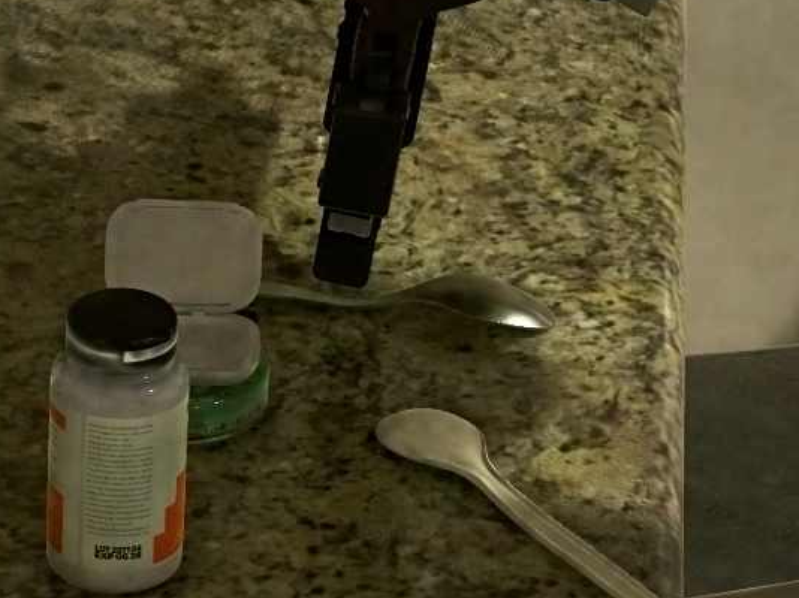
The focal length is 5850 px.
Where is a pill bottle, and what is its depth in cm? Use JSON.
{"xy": [102, 506], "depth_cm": 211.1}
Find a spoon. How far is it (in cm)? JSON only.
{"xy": [455, 452], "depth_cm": 220.9}
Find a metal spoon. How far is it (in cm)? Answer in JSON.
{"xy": [527, 310], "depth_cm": 230.3}
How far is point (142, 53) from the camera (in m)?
2.496
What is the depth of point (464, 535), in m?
2.179
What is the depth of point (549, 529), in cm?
218.1
